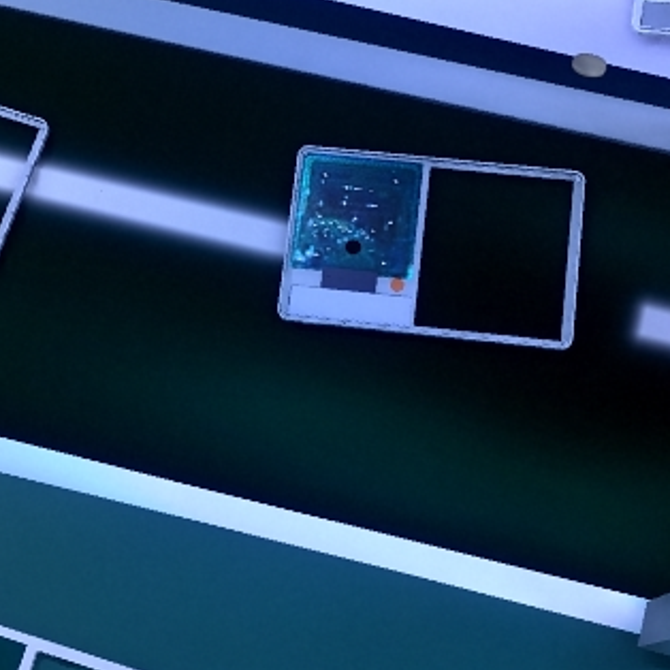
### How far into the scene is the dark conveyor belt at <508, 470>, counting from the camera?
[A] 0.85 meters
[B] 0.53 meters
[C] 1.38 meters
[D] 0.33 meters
[C] 1.38 meters

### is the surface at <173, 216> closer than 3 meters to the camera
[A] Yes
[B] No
[A] Yes

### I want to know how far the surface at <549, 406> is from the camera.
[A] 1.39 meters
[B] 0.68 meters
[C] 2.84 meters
[A] 1.39 meters

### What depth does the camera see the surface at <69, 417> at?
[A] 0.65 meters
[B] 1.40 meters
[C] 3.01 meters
[B] 1.40 meters

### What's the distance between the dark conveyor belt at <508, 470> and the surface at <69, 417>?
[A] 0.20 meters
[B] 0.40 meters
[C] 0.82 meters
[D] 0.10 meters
[B] 0.40 meters

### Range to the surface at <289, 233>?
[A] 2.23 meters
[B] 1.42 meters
[B] 1.42 meters

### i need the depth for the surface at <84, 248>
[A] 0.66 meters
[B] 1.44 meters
[B] 1.44 meters

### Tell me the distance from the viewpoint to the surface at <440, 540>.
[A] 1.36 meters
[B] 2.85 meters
[A] 1.36 meters

